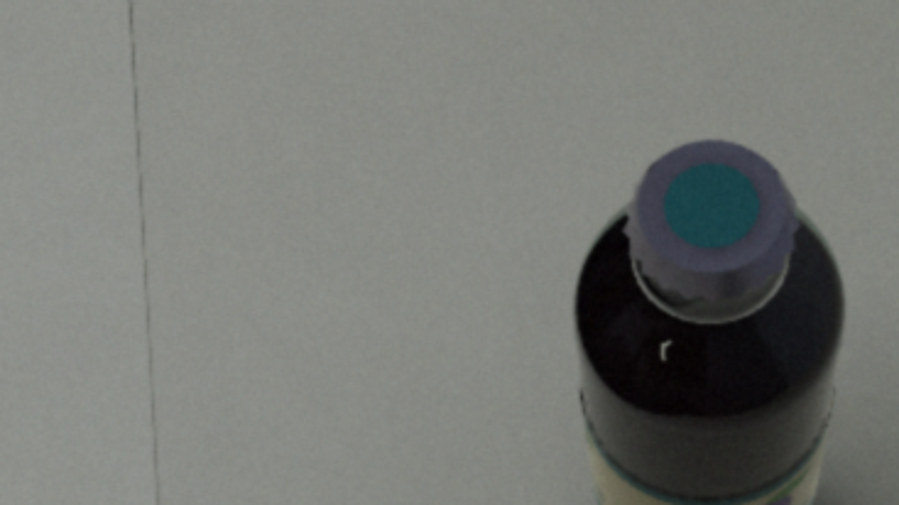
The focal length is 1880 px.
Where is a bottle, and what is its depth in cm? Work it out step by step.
Pixel: (687, 329)
Opposite edges: (581, 383), (835, 383)
Size in the image = 835 - 581 = 254 px
Real size: about 4.8 cm
Distance from the camera = focal length * real size / size in the image = 1880 * 4.8 / 254 = 35.5 cm
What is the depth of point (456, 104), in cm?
53.0
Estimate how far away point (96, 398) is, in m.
0.507
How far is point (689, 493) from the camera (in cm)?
37.7
